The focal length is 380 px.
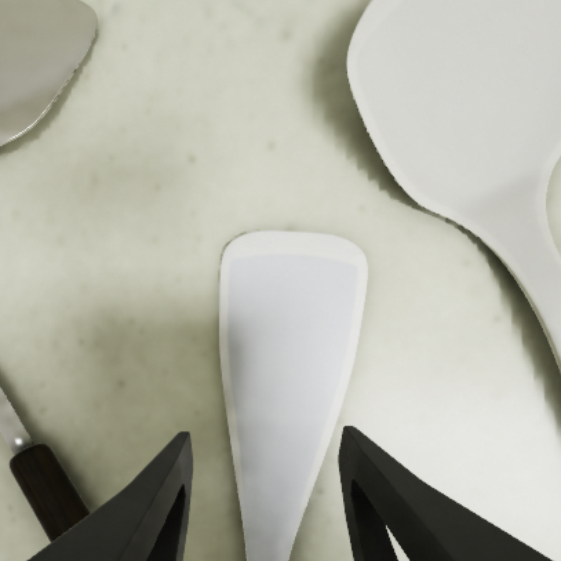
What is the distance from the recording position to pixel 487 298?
189 millimetres

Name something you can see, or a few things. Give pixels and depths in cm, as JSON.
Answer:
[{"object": "white plastic spatula", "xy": [433, 88], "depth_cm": 17.9}]

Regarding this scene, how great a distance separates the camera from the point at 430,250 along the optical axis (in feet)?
0.639

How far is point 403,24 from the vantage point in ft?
0.562

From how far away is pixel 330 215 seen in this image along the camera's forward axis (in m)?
0.201

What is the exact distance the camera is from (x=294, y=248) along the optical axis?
0.633 feet

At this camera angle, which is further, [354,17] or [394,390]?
[354,17]

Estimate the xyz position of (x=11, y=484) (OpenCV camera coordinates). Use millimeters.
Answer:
(-158, 120, 187)

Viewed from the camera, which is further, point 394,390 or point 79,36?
point 79,36

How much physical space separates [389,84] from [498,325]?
11.2 cm

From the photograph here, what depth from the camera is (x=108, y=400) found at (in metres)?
0.192

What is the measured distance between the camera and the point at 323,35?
0.217m

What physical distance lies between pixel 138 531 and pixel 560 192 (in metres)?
0.216

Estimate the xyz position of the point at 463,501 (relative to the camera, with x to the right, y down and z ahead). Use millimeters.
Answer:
(89, 110, 172)

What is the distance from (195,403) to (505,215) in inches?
6.62

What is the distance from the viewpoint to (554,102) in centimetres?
18.5

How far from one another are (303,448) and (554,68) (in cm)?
18.3
